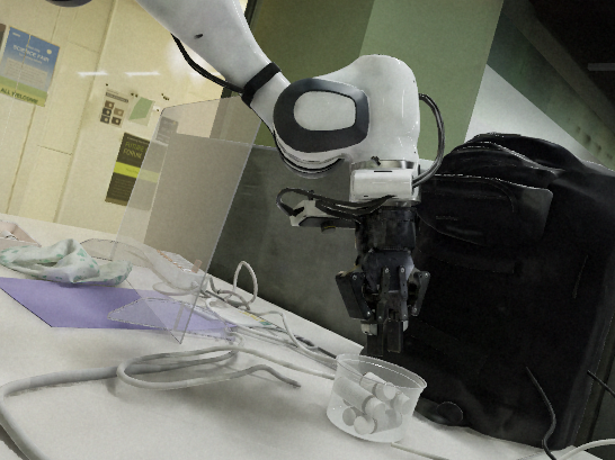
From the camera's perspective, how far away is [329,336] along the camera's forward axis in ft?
3.784

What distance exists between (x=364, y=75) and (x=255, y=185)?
0.990 meters

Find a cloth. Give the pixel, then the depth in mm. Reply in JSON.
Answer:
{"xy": [24, 259], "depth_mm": 1020}

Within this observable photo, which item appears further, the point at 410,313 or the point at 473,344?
the point at 473,344

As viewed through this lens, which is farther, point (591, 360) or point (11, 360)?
point (591, 360)

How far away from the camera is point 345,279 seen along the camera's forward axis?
61.1cm

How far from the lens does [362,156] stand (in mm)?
632

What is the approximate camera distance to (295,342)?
3.121ft

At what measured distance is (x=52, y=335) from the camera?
716 mm

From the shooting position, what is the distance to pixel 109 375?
61.2 cm

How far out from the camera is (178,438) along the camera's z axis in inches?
20.26

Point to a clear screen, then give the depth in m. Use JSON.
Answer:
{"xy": [193, 217], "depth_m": 0.942}

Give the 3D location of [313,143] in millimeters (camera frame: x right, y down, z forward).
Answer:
(8, -99, 617)

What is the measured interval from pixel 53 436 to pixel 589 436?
0.796 meters

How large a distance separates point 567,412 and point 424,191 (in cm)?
40.5

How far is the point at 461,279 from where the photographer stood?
2.790 ft

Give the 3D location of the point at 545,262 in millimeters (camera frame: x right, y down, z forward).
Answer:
(344, 47, 752)

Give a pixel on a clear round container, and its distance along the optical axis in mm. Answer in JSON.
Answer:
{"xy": [392, 405], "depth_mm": 615}

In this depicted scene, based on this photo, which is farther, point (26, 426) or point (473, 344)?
point (473, 344)

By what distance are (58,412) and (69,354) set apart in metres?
0.164
